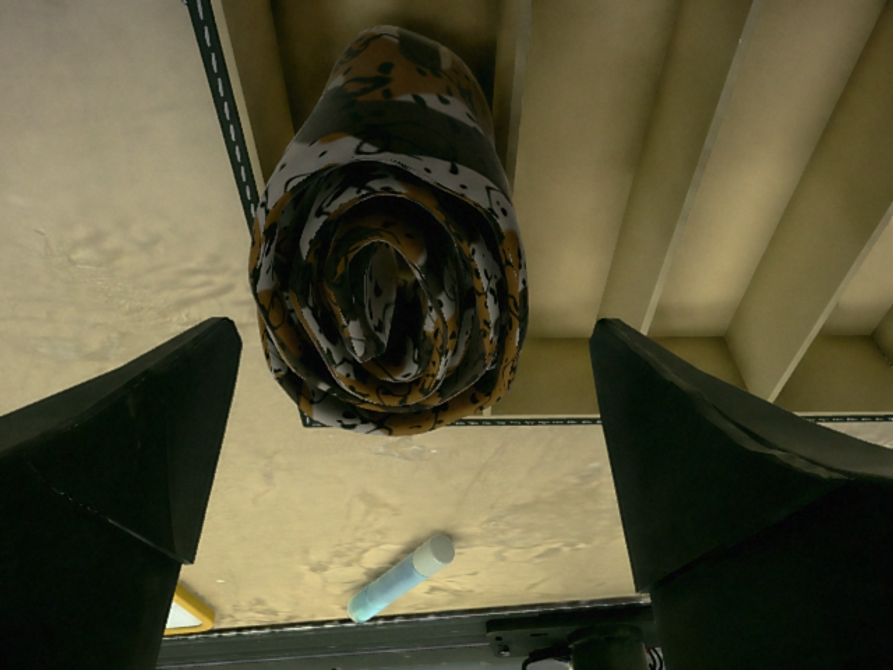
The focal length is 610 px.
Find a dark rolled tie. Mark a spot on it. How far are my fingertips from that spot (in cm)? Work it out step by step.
Where the fingertips would meet: pixel (417, 309), depth ≈ 14.4 cm
Dark rolled tie: pixel (413, 161), depth ≈ 12.2 cm
Ahead = object depth - fingertip depth = 12.2 - 14.4 = -2.2 cm
Right of the fingertips ≈ 0.0 cm
Down from the fingertips ≈ -2.9 cm
Total distance = √(ahead² + right² + down²) = √((-2.2)² + 0.0² + (-2.9)²) = 3.6 cm
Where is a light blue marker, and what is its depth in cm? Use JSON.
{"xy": [427, 556], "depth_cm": 40.5}
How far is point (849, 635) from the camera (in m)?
0.065
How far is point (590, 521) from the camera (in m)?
0.407
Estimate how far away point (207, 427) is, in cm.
13.3
